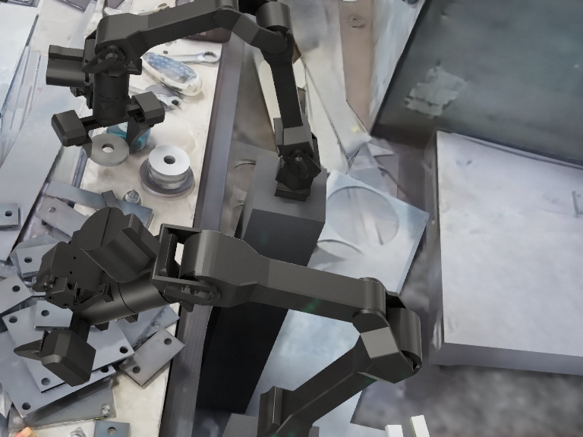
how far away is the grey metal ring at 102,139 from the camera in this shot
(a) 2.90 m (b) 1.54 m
(b) 1.54 m
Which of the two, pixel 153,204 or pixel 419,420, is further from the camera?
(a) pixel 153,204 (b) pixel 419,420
(b) pixel 419,420
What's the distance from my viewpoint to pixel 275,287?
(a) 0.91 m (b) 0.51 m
(a) 0.91 m
